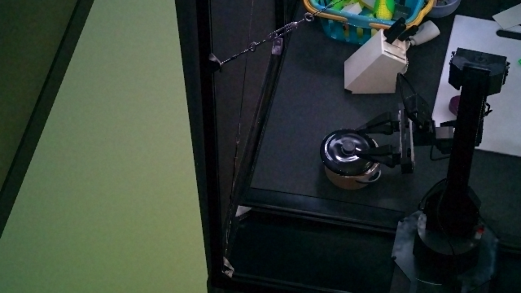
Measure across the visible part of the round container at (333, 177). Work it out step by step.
True size ≈ 11.0 cm
Opposite edges: (328, 178), (380, 175)
Apparent size = √((380 - 328)² + (178 - 175)²) = 52 px
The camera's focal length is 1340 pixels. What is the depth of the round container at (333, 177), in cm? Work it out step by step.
Depth = focal length · true size / apparent size = 1340 · 11.0 / 52 = 283.5 cm
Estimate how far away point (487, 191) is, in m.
2.725
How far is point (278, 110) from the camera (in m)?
2.868
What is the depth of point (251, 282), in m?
2.592
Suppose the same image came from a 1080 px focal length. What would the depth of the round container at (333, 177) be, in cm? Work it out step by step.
Depth = focal length · true size / apparent size = 1080 · 11.0 / 52 = 228.5 cm
